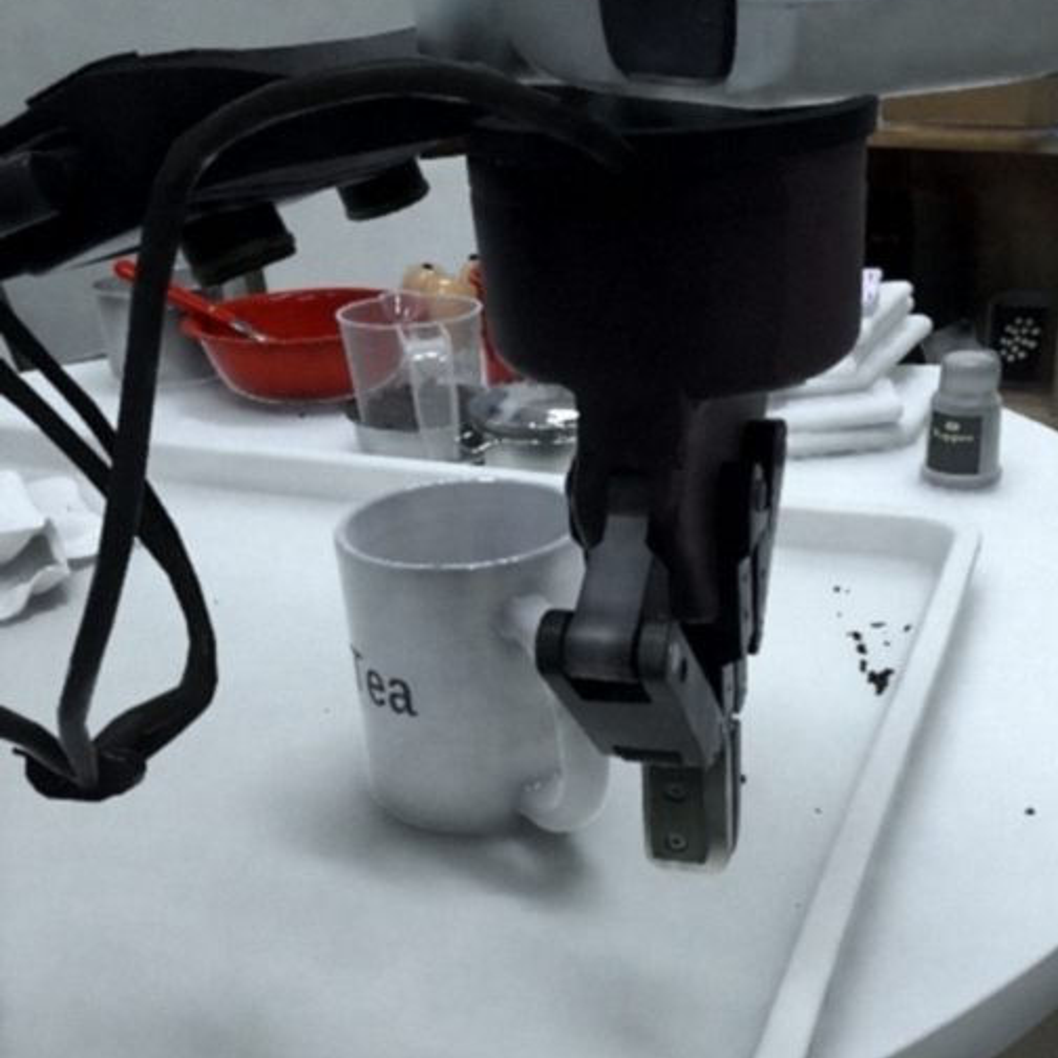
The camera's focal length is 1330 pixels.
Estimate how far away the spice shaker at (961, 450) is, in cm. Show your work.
Physical size ~ 5.0 cm
Opposite edges: (960, 490), (963, 397)
Apparent size = sqrt((963 - 960)**2 + (490 - 397)**2) = 93 px
Distance = focal length * physical size / apparent size = 1330 * 5.0 / 93 = 71.5 cm
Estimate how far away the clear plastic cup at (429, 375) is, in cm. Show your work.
Physical size ~ 7.4 cm
Opposite edges: (350, 374), (480, 377)
Apparent size = sqrt((480 - 350)**2 + (377 - 374)**2) = 130 px
Distance = focal length * physical size / apparent size = 1330 * 7.4 / 130 = 75.7 cm
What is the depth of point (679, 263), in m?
0.225
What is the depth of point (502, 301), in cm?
24.5
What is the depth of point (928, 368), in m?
0.893
